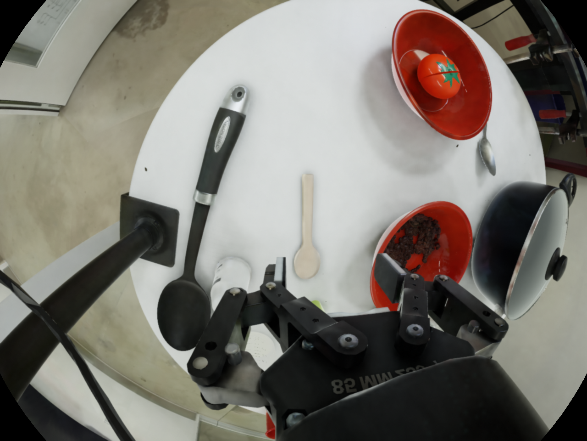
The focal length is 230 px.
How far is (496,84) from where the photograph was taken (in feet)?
0.760

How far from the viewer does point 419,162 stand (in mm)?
259

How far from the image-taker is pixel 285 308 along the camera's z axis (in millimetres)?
90

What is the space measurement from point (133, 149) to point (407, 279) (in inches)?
45.16

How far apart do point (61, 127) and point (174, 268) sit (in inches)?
53.58

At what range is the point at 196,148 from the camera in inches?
8.93

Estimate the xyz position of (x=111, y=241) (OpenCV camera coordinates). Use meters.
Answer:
(-0.542, 0.063, 0.525)

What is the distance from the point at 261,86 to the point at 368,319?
0.235 m

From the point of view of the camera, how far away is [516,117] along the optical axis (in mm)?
252

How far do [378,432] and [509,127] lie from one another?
1.607 ft

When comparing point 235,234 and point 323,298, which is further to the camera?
point 323,298

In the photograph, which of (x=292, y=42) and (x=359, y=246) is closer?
(x=292, y=42)

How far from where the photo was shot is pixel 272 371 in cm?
6.4

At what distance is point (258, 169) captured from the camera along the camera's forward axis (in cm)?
24.2

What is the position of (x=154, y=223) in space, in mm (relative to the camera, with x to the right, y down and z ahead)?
(-165, 4, 236)

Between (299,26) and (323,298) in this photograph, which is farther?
(323,298)

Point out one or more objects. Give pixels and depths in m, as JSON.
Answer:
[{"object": "black serving spoon", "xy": [181, 305], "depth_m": 0.274}, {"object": "glass lid", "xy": [550, 240], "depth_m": 0.183}, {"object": "wooden spoon", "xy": [308, 255], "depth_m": 0.275}, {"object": "black pot", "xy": [494, 228], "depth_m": 0.257}]

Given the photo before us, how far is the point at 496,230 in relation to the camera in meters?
0.253
